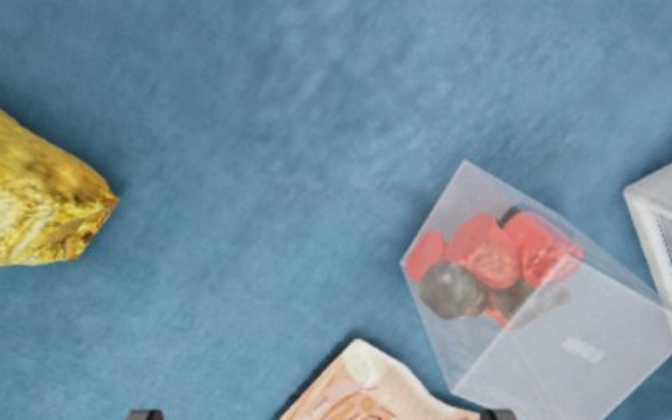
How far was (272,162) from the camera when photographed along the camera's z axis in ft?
0.876

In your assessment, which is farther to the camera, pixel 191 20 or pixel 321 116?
pixel 321 116

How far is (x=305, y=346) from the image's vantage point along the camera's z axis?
0.320 meters

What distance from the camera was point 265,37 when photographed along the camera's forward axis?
24.1 cm

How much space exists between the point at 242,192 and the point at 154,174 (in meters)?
0.052

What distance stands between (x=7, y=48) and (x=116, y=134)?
6.6cm

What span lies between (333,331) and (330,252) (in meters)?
0.064

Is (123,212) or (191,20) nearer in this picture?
(191,20)

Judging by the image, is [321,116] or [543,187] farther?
[543,187]

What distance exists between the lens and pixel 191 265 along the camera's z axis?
0.936ft

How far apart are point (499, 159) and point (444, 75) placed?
65 mm

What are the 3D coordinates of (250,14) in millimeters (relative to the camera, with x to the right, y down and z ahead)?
(-45, -104, 236)

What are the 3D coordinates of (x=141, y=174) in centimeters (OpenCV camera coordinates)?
(-11.5, -2.1, 26.0)

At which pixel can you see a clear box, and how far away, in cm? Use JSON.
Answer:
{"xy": [581, 349], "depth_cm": 19.9}

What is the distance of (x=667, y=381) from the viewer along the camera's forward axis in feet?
1.233

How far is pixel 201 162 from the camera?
262mm

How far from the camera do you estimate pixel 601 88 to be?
275 millimetres

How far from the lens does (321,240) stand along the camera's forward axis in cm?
29.0
